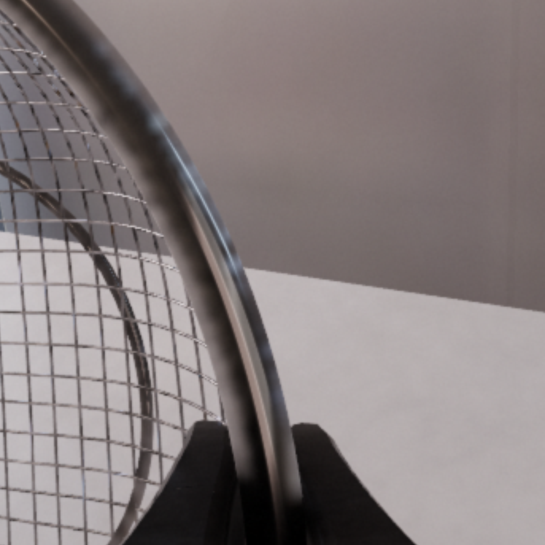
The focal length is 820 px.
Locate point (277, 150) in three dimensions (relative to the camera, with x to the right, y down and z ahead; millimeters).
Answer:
(5, -147, 970)

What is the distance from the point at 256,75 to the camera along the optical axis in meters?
0.938

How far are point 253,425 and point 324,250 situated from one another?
36.17 inches

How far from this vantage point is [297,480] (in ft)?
0.298

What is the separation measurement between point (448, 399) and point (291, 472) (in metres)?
0.302

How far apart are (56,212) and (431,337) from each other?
0.301 metres

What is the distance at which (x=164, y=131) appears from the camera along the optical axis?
0.286ft

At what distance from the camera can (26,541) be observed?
12.41 inches

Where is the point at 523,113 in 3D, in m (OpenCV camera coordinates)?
(0.249, -0.160, 0.827)

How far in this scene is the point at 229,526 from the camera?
0.091m

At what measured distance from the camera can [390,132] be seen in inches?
35.35

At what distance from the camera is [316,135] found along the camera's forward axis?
939mm

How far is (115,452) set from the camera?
14.18 inches

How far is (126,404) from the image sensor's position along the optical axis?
39.2 centimetres

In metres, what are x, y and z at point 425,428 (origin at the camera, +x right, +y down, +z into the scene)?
(0.064, 0.066, 0.362)
